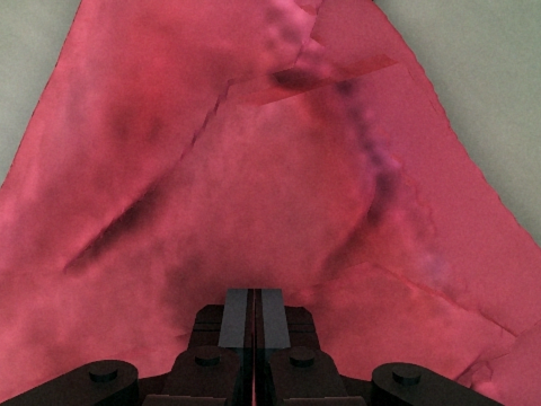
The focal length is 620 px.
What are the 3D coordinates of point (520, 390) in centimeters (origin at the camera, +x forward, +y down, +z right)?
(18.3, 5.5, 7.3)

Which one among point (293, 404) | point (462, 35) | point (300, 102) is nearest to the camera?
point (293, 404)

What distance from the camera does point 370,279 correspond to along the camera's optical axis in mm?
154

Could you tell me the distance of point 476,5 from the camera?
0.546 ft

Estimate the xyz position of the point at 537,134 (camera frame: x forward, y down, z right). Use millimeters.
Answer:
(175, -19, 74)

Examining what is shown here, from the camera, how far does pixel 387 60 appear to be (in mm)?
156

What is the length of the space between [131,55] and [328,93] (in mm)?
48

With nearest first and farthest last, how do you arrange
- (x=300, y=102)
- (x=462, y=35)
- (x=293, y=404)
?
(x=293, y=404) → (x=300, y=102) → (x=462, y=35)

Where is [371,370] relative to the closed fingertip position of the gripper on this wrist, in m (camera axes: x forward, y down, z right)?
(0.006, 0.011, 0.030)

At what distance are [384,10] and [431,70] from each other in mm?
21

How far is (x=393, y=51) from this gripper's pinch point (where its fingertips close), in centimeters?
8.0

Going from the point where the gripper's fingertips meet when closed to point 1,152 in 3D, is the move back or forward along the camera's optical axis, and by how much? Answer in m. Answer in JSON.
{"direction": "forward", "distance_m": 0.019}

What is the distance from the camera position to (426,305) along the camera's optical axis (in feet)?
0.525

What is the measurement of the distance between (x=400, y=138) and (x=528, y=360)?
0.262 feet

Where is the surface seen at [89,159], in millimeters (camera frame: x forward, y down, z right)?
(150, -11, -44)

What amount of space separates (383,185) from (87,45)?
0.080m

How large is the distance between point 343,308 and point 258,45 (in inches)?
2.63

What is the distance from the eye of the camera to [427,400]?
0.103 meters

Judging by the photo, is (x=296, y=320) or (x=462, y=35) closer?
(x=296, y=320)

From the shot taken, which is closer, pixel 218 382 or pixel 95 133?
pixel 218 382

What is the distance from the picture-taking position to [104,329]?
0.525ft

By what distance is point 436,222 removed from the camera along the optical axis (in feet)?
0.527

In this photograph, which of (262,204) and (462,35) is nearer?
(262,204)

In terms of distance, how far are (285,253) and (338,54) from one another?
1.99 inches

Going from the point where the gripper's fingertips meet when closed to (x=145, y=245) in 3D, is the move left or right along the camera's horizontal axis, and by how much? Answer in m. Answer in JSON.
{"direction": "left", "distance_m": 0.027}

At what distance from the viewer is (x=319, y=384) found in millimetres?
107

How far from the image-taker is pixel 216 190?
147mm
